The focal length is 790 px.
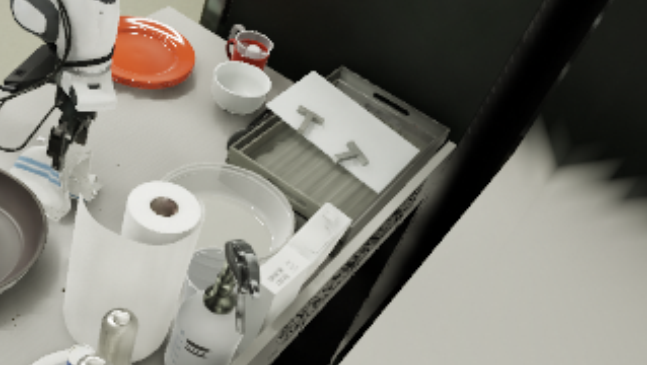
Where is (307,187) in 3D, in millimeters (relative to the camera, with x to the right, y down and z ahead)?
(-34, 11, 1587)

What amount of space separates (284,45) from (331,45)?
13.0cm

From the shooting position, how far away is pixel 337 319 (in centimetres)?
214.1

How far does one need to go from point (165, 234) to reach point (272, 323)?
0.28 m

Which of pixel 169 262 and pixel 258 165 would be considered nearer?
pixel 169 262

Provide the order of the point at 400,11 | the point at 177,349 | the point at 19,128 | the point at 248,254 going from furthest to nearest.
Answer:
the point at 400,11, the point at 19,128, the point at 177,349, the point at 248,254

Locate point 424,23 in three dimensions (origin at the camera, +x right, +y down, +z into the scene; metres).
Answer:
(0.210, -0.337, 1.779)

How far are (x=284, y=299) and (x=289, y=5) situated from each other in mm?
898

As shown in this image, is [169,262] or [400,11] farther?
[400,11]

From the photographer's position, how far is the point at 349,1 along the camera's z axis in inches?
72.53

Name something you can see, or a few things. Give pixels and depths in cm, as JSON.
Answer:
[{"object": "white paper towel roll", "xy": [157, 236], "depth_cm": 106.2}, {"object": "white board", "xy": [327, 106], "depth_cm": 176.4}, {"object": "white bowl", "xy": [242, 84], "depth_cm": 182.0}]

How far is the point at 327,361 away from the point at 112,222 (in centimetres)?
100.7

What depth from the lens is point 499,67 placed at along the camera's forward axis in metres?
1.74

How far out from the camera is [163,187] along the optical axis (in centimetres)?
112.5

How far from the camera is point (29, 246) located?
1.30 metres

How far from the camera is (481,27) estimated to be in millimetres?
1723

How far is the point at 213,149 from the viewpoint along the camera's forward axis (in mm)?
1666

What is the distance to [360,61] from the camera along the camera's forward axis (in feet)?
6.23
